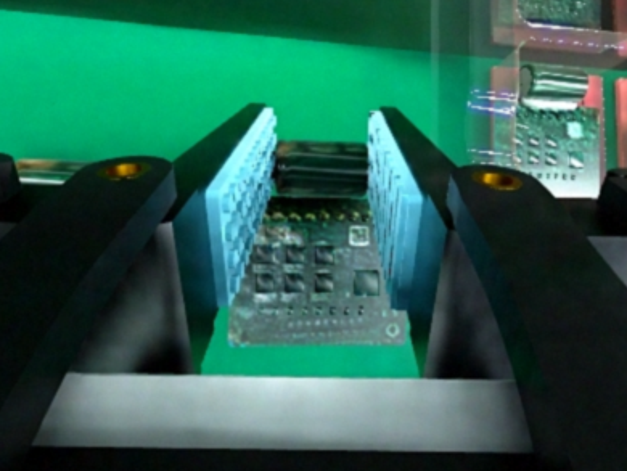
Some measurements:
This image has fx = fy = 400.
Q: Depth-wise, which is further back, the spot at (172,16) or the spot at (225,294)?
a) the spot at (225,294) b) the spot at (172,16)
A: b) the spot at (172,16)
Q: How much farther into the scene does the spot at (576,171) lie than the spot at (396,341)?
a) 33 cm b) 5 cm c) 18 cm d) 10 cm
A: b) 5 cm
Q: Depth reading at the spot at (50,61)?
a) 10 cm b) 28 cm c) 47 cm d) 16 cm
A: d) 16 cm
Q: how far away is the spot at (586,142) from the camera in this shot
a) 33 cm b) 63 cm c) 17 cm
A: c) 17 cm
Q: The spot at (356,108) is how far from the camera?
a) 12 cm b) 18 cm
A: b) 18 cm
